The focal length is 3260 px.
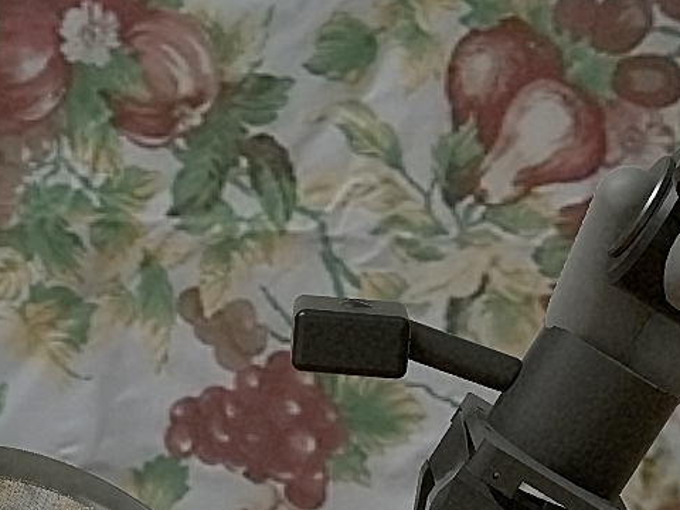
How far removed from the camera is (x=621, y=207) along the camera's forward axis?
3.757 ft

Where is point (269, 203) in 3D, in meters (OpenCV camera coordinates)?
(-0.036, -0.026, 1.653)

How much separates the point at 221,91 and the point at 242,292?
0.337 ft

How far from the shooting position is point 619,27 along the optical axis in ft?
5.33

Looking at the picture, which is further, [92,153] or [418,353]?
[92,153]

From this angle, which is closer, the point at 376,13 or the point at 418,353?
the point at 418,353

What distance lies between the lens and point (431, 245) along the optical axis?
1647mm

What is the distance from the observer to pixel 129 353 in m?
1.68

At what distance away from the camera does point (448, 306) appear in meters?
1.65

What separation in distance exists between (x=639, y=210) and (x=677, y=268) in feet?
0.10

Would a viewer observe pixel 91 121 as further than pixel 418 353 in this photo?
Yes

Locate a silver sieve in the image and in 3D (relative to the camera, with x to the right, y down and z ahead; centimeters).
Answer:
[119, 506], at (-8.4, 9.6, 124.6)

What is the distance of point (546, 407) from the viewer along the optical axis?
46.11 inches

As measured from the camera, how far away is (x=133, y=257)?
1.67 m

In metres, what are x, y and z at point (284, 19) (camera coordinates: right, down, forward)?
(-0.028, -0.118, 1.641)

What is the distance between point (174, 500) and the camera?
1686mm

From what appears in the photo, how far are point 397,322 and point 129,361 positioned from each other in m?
0.53

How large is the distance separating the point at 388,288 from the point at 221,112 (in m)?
0.12
